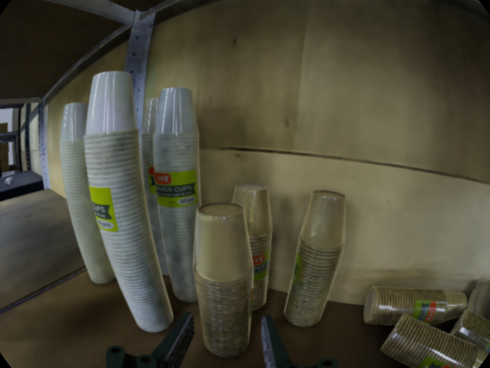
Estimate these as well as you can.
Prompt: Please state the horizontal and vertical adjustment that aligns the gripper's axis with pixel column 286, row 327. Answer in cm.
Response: right by 6.7, then down by 4.7

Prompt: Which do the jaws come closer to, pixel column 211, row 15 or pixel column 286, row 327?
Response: pixel column 286, row 327

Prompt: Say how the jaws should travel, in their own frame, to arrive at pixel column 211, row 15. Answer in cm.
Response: left by 3.7, then up by 39.2, then forward by 3.7

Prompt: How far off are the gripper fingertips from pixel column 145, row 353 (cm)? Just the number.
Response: 11.3

